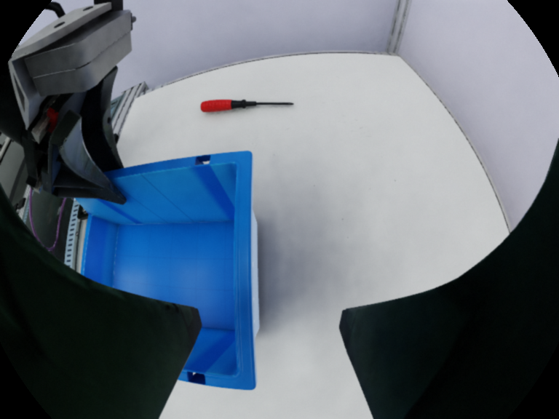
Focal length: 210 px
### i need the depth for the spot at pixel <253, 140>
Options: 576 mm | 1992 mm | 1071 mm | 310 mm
310 mm

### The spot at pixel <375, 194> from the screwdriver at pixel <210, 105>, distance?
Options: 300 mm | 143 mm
300 mm

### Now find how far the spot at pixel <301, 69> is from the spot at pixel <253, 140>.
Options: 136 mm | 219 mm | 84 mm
219 mm

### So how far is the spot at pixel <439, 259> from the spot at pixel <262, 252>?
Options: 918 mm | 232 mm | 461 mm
232 mm

